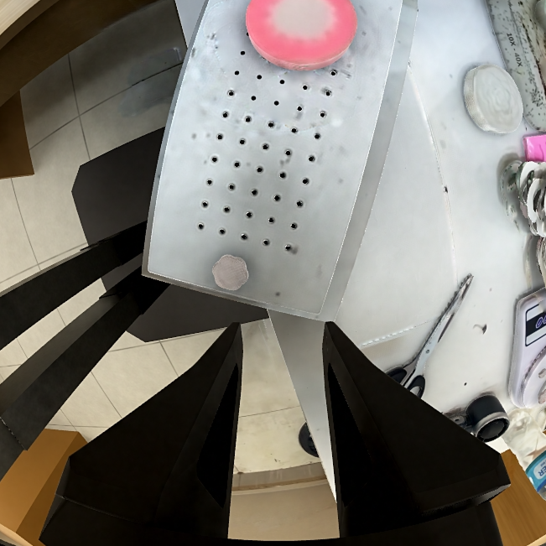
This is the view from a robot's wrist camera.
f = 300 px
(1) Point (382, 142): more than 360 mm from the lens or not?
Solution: no
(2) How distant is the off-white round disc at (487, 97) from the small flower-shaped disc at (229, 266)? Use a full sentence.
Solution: Taking depth into account, the small flower-shaped disc at (229, 266) and the off-white round disc at (487, 97) are 287 mm apart.
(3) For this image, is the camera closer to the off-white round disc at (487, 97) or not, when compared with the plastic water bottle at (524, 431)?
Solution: yes
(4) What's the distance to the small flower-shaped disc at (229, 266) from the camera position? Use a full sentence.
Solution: Relative to the camera, the small flower-shaped disc at (229, 266) sits at a depth of 129 mm.
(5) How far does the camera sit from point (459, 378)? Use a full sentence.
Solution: The distance from the camera to point (459, 378) comes out to 333 mm.
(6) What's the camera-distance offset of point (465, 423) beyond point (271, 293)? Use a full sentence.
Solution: The additional distance from the camera to point (465, 423), beyond point (271, 293), is 184 mm.
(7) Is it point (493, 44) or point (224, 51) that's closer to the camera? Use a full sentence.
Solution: Of point (493, 44) and point (224, 51), the camera is closer to point (224, 51).
